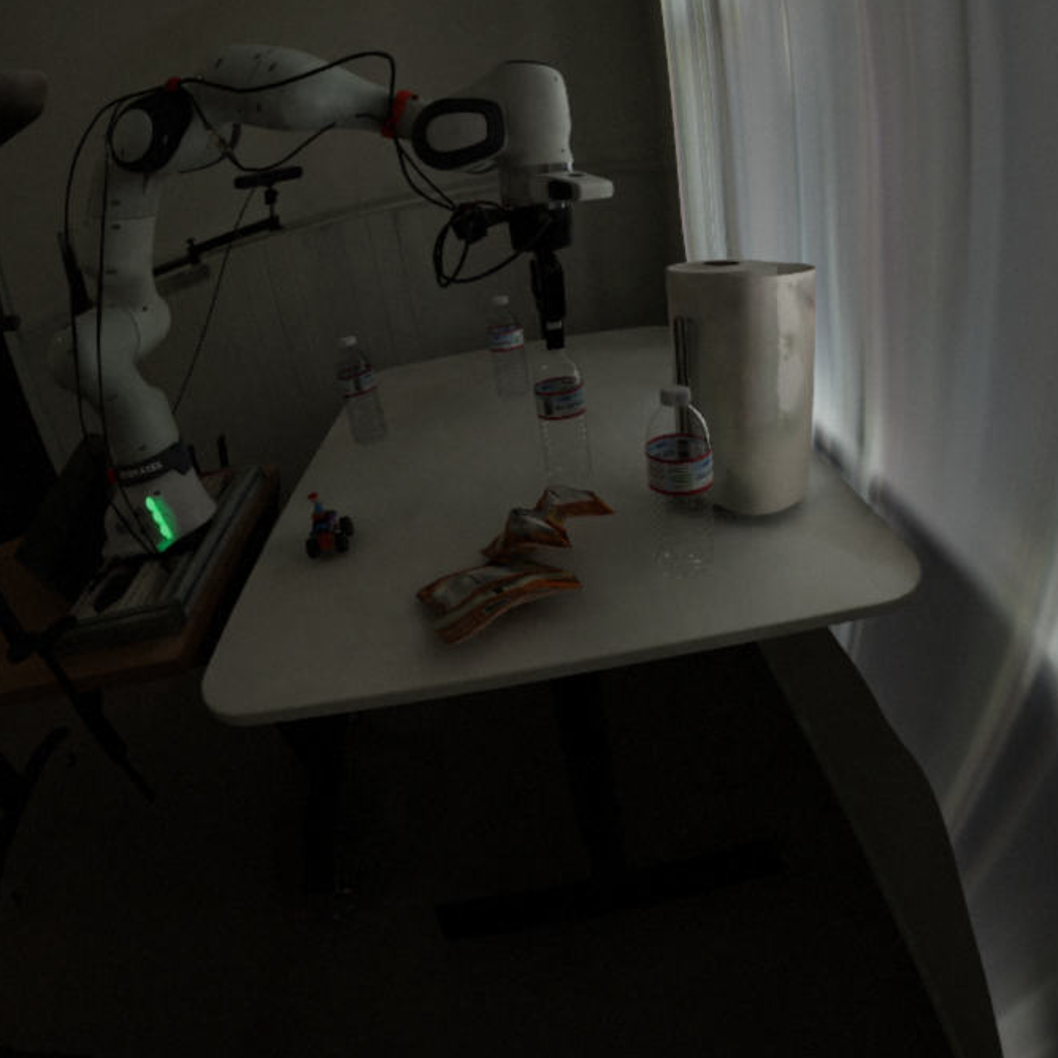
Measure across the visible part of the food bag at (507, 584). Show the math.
Real size ~ 13.0 cm
Edge pixels: (436, 616), (548, 566)
Size in pixels = sqrt((548 - 436)**2 + (616 - 566)**2) = 123 px
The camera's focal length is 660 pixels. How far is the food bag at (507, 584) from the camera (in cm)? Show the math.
Distance = focal length * real size / size in pixels = 660 * 13.0 / 123 = 69.8 cm
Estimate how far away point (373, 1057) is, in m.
0.92
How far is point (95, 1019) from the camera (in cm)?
91.0
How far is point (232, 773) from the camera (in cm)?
148.0
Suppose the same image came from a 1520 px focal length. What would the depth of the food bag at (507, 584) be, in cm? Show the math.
Distance = focal length * real size / size in pixels = 1520 * 13.0 / 123 = 160.7 cm
